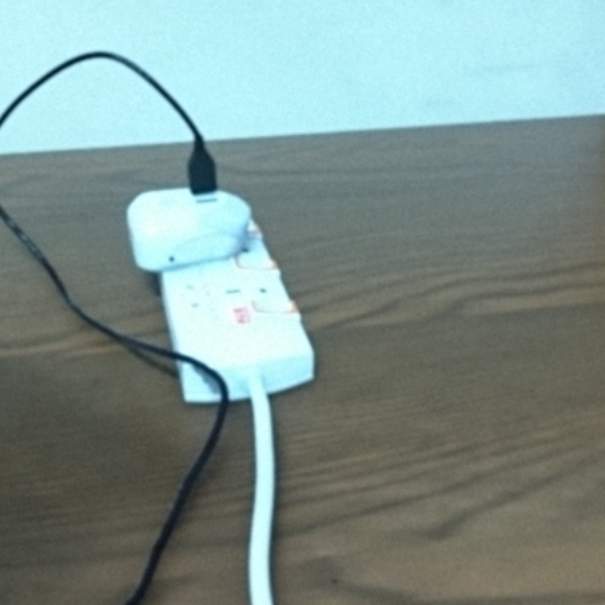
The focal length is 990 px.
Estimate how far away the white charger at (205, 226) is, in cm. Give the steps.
Physical span ≈ 6.8 cm
Edges: (129, 234), (249, 222)
Span in the image = √((249 - 129)² + (234 - 222)²) = 121 px
Distance = focal length · physical span / span in the image = 990 · 6.8 / 121 = 55.6 cm
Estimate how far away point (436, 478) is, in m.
0.432
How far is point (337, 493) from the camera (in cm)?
42.3
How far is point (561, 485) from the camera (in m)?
0.427
